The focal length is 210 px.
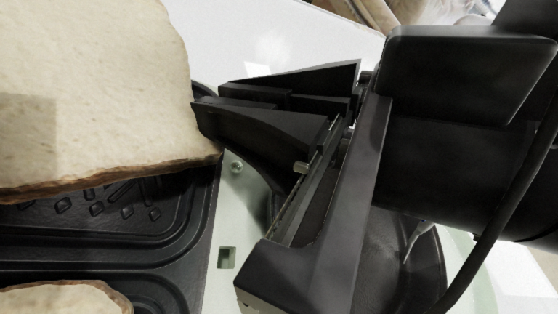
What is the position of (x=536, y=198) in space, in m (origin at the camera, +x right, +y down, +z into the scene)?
(0.067, 0.011, 0.054)

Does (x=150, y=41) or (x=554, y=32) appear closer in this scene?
(x=554, y=32)

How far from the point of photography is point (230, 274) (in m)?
0.11

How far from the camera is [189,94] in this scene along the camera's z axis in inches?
4.97

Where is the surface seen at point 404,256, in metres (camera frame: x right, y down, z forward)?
(0.109, 0.086, 0.181)

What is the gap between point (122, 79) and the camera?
112mm

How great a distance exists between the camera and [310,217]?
2.18 inches

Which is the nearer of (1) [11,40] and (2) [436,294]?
(1) [11,40]

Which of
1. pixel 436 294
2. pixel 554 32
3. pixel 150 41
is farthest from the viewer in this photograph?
pixel 436 294

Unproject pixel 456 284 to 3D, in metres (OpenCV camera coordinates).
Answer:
(0.048, 0.035, 0.057)

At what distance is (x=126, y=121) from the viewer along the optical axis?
0.10 meters

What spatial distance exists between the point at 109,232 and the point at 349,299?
11.8cm

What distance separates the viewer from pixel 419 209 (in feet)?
0.23

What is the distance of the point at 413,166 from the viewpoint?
0.06 metres

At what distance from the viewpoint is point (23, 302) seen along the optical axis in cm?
6.9

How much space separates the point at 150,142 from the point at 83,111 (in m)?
0.03

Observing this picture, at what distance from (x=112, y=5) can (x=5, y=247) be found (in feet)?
0.44

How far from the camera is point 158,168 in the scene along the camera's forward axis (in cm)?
10.7

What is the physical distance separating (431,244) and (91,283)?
22.9 cm

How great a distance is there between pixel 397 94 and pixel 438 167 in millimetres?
24

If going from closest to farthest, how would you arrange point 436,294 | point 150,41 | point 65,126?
1. point 65,126
2. point 150,41
3. point 436,294

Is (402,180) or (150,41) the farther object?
(150,41)

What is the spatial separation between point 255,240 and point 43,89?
128 millimetres
